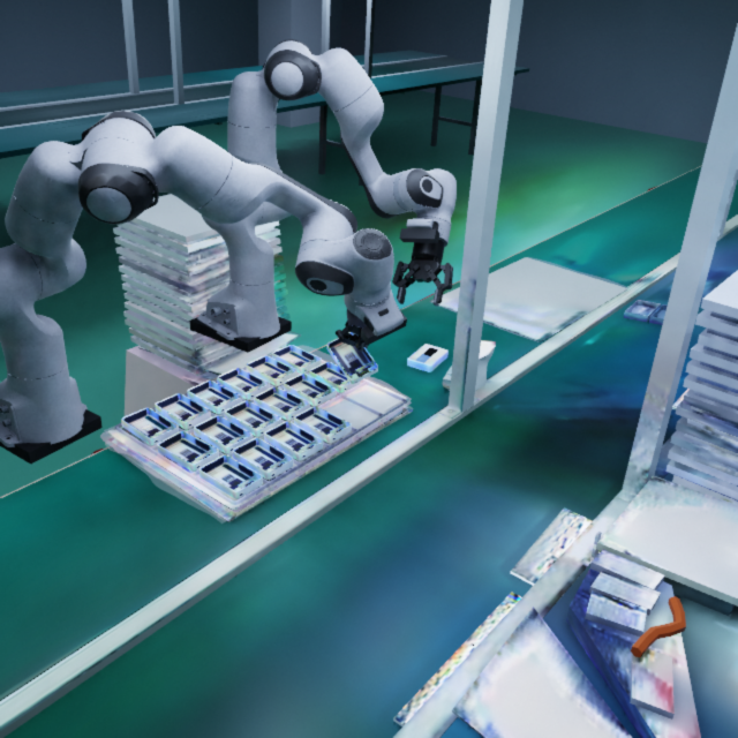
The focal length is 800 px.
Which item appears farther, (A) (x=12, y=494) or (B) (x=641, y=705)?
(A) (x=12, y=494)

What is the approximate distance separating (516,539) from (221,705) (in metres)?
0.604

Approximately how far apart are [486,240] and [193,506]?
77.4cm

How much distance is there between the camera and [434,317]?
7.398 feet

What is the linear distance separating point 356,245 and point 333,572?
567 millimetres

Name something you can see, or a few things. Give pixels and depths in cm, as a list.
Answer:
- metal upright post [476,236]: 161.2 cm

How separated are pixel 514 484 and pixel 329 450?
377mm

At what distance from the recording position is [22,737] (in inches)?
41.46

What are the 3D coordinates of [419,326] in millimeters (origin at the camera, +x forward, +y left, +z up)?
(2196, -137, 115)

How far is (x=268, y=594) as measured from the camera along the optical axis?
51.28 inches

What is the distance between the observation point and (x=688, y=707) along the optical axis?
1092 mm

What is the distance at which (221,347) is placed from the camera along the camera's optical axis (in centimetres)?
288.0

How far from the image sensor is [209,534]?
1.402m

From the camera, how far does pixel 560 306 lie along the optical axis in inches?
93.17

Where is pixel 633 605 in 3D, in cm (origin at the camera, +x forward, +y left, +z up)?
(123.9, -40.9, -36.6)

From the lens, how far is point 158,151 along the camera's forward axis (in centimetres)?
126.4

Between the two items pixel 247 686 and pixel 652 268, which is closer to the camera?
pixel 247 686

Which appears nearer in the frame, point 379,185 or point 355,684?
point 355,684
